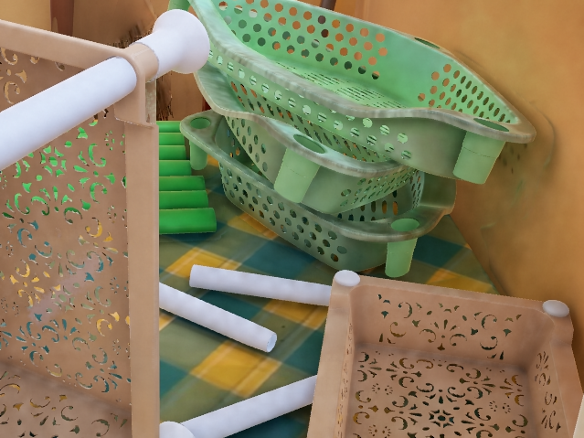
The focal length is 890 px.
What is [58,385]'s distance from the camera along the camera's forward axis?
22.10 inches

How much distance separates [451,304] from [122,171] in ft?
0.965

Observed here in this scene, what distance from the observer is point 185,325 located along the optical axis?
0.675m

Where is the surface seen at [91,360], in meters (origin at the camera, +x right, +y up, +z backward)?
(-0.121, -0.086, -0.538)

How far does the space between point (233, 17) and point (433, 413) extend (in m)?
0.439

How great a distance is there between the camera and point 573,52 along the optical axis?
0.650 m

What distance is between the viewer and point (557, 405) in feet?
1.899

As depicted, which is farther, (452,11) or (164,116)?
(164,116)

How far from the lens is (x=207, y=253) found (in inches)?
30.26

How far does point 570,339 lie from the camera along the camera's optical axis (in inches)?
24.75

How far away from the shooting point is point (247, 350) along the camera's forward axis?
2.147 ft

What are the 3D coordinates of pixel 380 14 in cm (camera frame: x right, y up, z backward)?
(12.3, 28.5, -123.7)

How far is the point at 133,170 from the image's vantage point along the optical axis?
0.408m

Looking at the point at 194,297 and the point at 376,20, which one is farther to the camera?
the point at 376,20

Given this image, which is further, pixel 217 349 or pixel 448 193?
pixel 448 193

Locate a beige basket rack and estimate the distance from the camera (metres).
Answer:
(53, 115), 0.326 metres

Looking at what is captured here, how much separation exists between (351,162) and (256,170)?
0.853 ft

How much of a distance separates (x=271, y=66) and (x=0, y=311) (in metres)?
0.291

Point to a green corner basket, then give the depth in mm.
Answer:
(414,63), 878 mm
